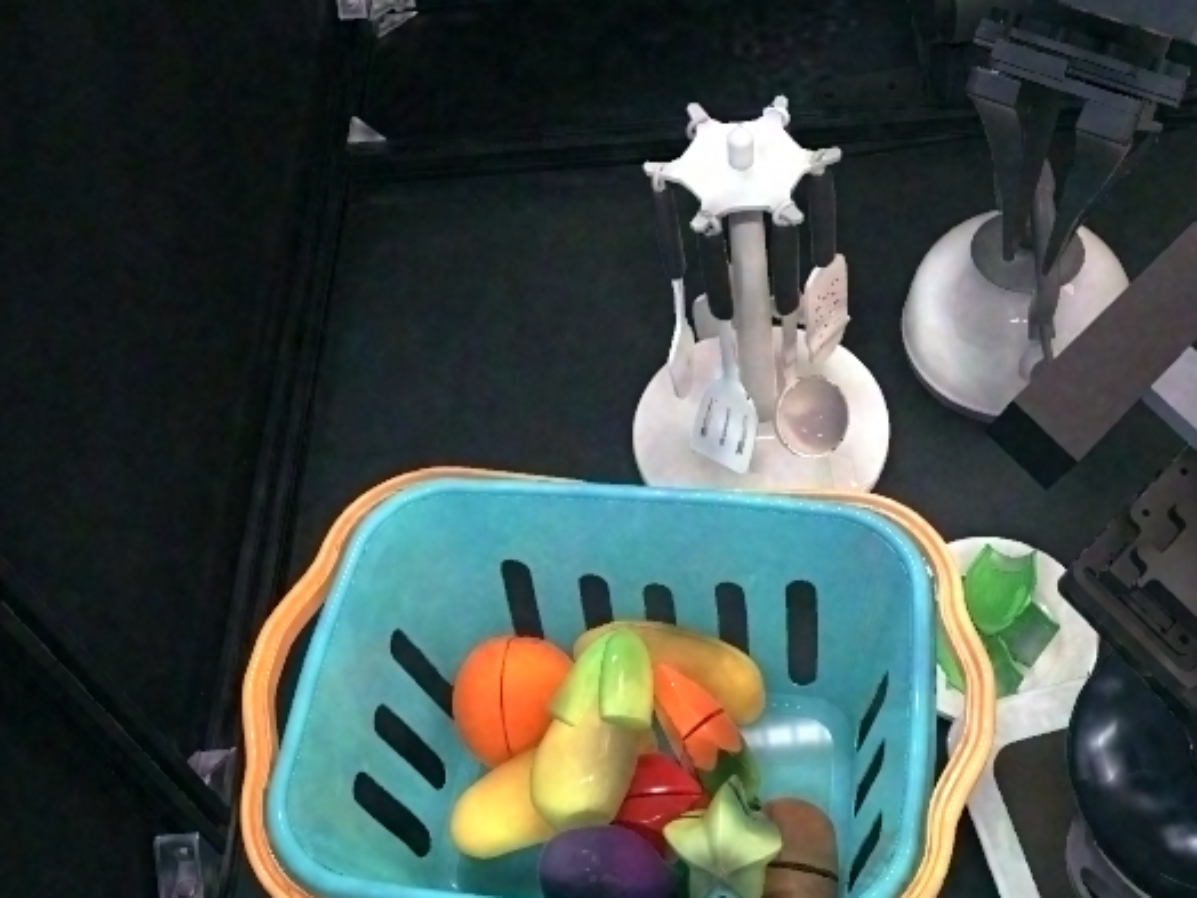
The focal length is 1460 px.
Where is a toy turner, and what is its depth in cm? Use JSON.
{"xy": [709, 261], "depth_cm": 61.5}
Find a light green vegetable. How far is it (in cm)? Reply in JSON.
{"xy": [615, 661], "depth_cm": 61.1}
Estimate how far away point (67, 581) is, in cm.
56.8
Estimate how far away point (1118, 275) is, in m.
0.76
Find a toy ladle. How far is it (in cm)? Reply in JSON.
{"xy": [796, 410], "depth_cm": 71.7}
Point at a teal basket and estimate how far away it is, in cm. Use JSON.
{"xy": [876, 624], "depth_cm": 61.6}
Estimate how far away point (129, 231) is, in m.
0.65
